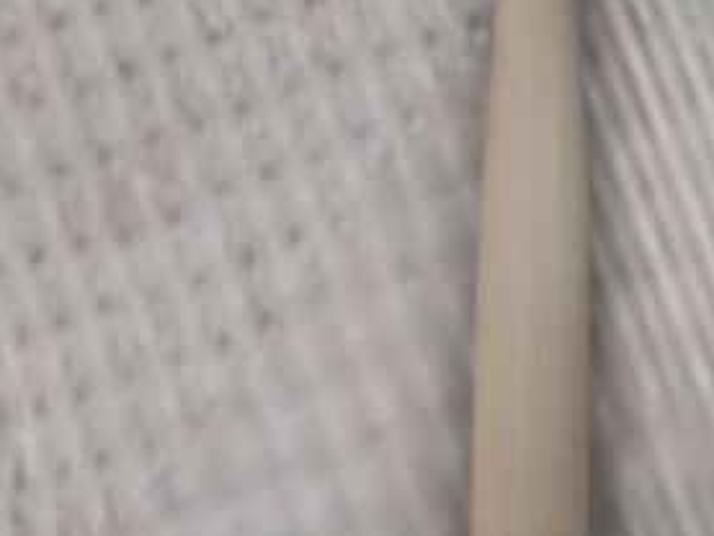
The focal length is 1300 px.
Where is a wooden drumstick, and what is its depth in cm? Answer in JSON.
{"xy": [521, 114], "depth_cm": 18.8}
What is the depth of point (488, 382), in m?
0.187
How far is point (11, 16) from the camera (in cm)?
21.0
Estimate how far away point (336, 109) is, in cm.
20.5
